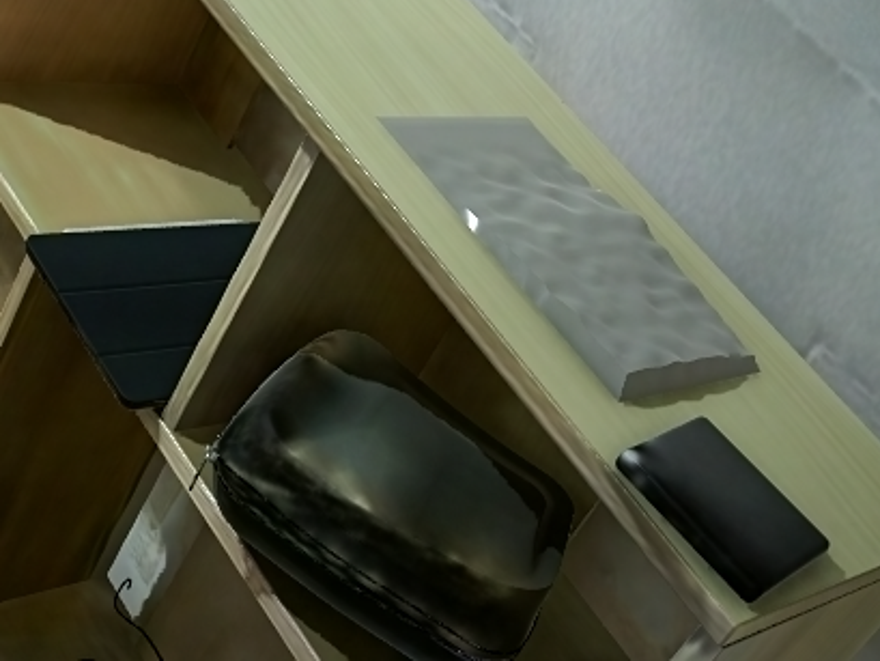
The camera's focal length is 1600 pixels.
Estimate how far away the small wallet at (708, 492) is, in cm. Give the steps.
True span ≈ 10.3 cm
Edge pixels: (653, 437), (791, 575)
Span in the image = sqrt((791 - 653)^2 + (575 - 437)^2) = 195 px
Distance = focal length * true span / span in the image = 1600 * 10.3 / 195 = 84.5 cm
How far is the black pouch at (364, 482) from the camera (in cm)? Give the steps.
True span ≈ 23.1 cm
Edge pixels: (251, 394), (537, 617)
Span in the image = sqrt((537 - 251)^2 + (617 - 394)^2) = 363 px
Distance = focal length * true span / span in the image = 1600 * 23.1 / 363 = 101.8 cm
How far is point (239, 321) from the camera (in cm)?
107.6
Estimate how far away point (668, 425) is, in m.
0.914
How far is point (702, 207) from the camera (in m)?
1.159
